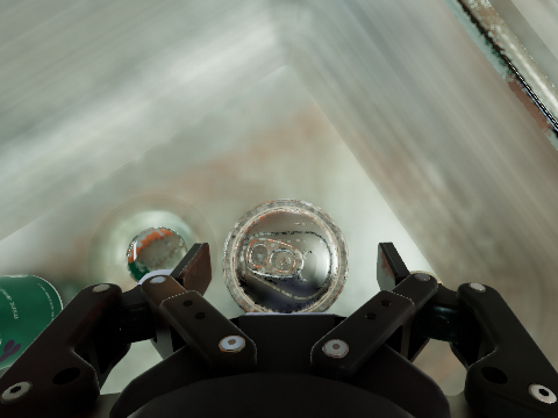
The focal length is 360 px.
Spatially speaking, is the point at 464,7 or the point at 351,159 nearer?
the point at 464,7

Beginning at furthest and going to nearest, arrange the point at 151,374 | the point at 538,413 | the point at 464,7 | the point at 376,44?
the point at 376,44, the point at 464,7, the point at 151,374, the point at 538,413

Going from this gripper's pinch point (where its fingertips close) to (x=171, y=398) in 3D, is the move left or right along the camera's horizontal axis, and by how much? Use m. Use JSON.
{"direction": "left", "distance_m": 0.026}

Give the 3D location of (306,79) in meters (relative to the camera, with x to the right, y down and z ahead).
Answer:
(0.021, -0.097, 0.267)

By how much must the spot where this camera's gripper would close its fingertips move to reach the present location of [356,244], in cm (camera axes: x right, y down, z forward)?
(4.7, 0.4, 5.7)

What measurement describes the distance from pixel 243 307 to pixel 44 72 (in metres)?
0.18

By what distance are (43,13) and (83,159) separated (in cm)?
10.4

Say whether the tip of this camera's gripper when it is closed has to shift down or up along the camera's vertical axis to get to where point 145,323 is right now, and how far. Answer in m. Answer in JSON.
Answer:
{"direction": "down", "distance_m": 0.020}

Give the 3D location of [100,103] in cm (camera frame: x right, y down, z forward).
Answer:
(-12.1, -7.2, 25.4)

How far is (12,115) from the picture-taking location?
23.4cm

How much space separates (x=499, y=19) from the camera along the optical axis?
0.14m

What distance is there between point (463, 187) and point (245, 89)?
169 mm

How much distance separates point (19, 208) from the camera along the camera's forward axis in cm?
26.9

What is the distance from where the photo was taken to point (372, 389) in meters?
0.09

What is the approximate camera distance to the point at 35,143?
0.835 feet

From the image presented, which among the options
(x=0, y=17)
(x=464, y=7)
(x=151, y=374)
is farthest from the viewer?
(x=0, y=17)

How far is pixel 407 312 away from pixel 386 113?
17.1 cm

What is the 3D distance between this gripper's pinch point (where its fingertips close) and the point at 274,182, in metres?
0.08

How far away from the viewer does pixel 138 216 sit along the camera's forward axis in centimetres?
26.8

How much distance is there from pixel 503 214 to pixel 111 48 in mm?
261

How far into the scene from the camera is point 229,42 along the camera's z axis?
26.0 cm

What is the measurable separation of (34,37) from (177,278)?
0.507 ft

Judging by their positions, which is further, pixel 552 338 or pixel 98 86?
pixel 98 86

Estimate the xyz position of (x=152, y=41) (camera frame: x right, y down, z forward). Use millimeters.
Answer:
(-81, -109, 239)

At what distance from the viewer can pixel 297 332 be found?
0.353 feet

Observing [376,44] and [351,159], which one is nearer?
[376,44]

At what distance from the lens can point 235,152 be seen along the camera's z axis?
26.5 cm
